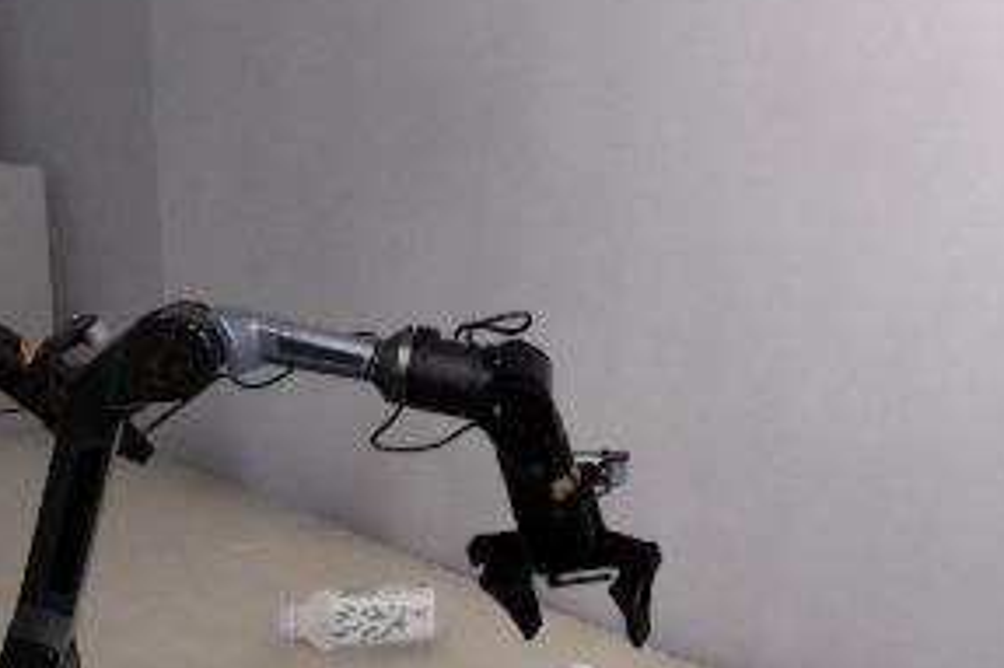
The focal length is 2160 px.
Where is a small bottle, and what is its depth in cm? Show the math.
Location: (362, 610)
Edges: (291, 622), (447, 612)
Size in pixels = √((447 − 291)² + (622 − 612)²) = 156 px
Actual size ≈ 16.6 cm
Depth = focal length × actual size / size in pixels = 2160 × 16.6 / 156 = 229.8 cm
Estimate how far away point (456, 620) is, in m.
2.426
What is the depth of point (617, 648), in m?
2.302
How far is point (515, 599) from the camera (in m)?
1.746
